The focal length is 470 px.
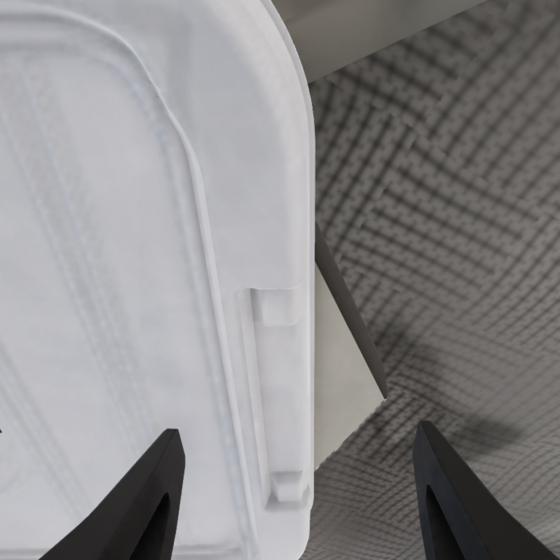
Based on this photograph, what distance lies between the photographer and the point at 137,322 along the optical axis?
0.116 meters

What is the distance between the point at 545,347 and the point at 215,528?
45.3cm

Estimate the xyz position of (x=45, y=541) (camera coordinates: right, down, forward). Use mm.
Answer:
(-91, 102, 184)

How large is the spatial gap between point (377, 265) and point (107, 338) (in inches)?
13.82

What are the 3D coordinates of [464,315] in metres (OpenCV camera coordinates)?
(0.188, 0.037, 0.465)

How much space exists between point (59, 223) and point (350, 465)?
617 millimetres

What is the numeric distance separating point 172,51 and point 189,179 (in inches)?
0.96

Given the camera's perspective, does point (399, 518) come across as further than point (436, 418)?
Yes

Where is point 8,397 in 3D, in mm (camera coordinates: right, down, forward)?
(-75, 33, 133)

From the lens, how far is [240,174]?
8.3cm

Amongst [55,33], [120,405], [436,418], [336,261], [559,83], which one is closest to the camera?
[55,33]

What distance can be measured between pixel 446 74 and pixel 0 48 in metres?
0.341

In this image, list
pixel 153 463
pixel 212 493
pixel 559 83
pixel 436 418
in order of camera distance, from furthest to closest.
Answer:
1. pixel 436 418
2. pixel 559 83
3. pixel 212 493
4. pixel 153 463

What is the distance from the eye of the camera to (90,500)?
0.165 meters

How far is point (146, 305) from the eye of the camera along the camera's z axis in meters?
0.113

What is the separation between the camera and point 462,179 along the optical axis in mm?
395

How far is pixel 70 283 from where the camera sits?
109 millimetres

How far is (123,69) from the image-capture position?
0.081 m

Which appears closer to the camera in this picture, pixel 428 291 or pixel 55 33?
pixel 55 33

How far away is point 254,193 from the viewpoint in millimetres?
85

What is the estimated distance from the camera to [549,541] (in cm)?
76.9

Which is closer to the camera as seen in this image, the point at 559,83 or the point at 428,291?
the point at 559,83
